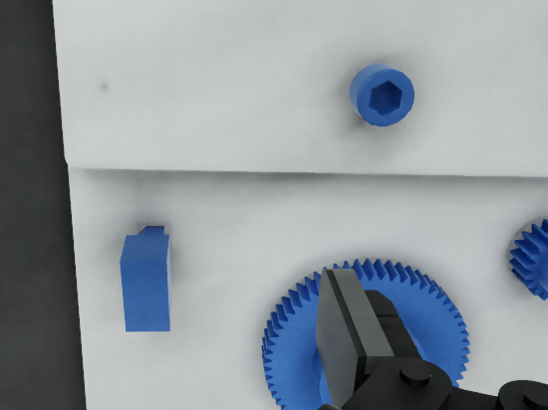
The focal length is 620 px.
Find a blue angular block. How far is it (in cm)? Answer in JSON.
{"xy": [138, 297], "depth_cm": 16.2}
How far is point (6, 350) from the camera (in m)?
0.209
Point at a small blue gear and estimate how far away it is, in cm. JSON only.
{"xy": [545, 260], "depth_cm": 17.4}
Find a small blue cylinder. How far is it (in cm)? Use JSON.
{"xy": [388, 97], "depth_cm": 14.2}
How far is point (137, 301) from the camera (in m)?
0.162
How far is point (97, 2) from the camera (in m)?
0.142
